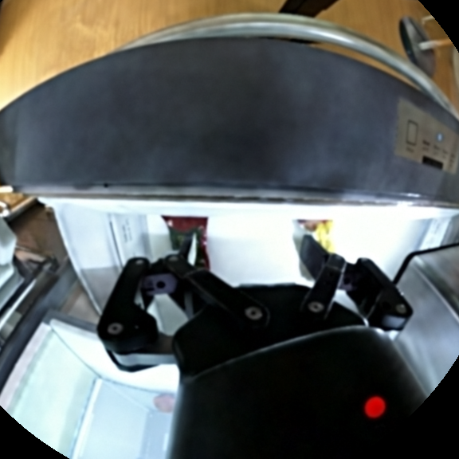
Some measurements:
Input: Before grasping pixel (185, 226), does the gripper need to go left?
Output: yes
Input: gripper pushed 3 centimeters where it points... still short of pixel (90, 290)?
Output: yes
Input: Is pixel (90, 290) on the left or right of the gripper as seen in the photo?
Output: left
